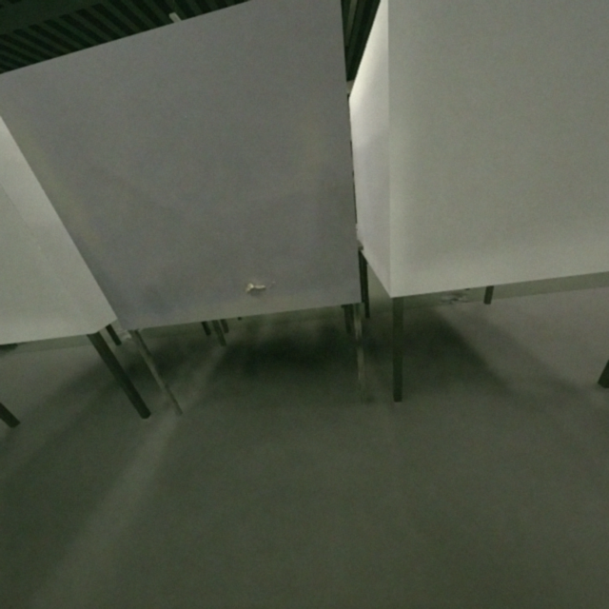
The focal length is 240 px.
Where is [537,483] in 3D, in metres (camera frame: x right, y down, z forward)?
(0.931, 0.718, 0.949)

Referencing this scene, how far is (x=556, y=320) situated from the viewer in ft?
5.952

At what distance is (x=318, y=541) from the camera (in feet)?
2.957

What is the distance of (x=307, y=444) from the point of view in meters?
1.252

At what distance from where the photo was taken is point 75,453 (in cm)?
144.5

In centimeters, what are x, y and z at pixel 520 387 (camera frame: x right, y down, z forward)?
(122.9, 47.3, 134.6)

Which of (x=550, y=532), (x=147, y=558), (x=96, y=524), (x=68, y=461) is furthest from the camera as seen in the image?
(x=68, y=461)

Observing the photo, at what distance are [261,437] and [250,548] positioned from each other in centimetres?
46.5

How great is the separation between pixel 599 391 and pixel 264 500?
5.891 ft

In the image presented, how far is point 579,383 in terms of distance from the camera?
131.3 centimetres

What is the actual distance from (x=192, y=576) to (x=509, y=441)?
1.435 m

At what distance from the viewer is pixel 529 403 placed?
1252 millimetres

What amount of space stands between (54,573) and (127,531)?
254 millimetres

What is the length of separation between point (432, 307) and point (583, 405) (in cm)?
118.7

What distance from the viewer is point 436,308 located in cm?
224.0

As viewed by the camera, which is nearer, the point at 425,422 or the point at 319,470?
the point at 319,470

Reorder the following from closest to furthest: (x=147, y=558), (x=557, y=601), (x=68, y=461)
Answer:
(x=557, y=601) → (x=147, y=558) → (x=68, y=461)

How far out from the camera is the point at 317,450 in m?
1.216

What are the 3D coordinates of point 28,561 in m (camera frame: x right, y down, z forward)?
(-1.160, 1.080, 0.995)

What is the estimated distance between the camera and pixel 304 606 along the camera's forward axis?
0.766 meters

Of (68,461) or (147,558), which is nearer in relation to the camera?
(147,558)

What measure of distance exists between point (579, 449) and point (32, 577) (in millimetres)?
2325
